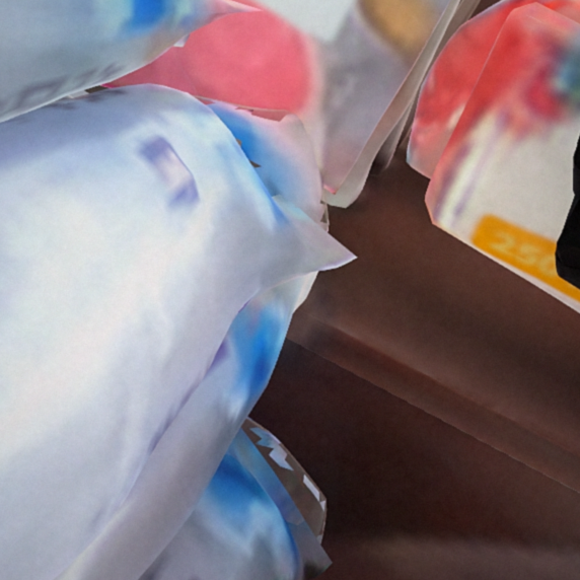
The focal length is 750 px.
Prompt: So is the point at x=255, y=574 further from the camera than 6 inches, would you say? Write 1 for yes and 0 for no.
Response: 1

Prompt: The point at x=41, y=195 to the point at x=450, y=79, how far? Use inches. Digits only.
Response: 9.2

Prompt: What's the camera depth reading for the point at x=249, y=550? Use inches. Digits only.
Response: 10.2

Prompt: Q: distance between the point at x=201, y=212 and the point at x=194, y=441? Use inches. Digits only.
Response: 3.0

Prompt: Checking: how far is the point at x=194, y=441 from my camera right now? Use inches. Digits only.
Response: 8.8

